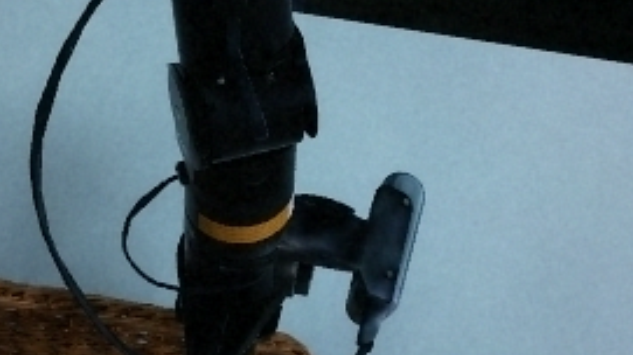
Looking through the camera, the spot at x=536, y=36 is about 8 ft away.
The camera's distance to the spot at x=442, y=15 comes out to 8 ft.
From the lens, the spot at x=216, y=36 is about 4 ft away.
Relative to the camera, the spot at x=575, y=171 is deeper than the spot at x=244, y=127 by 1 ft.
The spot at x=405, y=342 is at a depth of 5 ft.
